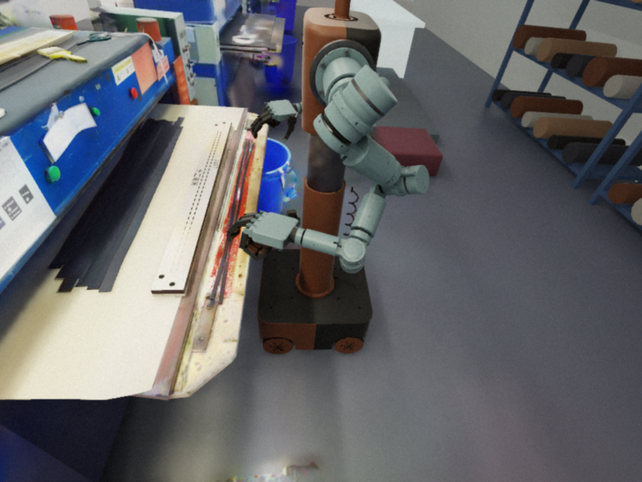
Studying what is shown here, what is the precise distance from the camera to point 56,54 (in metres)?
1.066

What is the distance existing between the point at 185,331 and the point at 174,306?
0.263 feet

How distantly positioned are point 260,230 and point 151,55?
111.7 cm

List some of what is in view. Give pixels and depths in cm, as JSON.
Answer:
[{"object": "long black strip", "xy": [112, 273], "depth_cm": 87.6}]

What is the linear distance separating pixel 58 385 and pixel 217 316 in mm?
327

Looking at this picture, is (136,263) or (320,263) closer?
(136,263)

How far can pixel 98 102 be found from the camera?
1.037 m

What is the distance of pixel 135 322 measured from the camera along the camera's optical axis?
2.565 ft

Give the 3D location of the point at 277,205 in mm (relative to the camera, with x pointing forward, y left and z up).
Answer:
(2296, 304, 248)

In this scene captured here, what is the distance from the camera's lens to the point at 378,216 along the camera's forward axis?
0.875m

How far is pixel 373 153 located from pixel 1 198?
2.574 ft

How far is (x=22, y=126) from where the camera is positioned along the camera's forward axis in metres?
0.750

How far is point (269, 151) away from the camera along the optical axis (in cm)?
237.1

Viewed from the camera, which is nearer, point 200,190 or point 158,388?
point 158,388

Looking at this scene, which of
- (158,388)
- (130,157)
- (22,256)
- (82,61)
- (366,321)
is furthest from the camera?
(366,321)

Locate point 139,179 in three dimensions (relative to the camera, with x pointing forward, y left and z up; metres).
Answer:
(1.197, 0.652, 0.220)

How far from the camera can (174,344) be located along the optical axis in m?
0.751

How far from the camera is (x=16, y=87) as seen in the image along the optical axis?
0.890 m
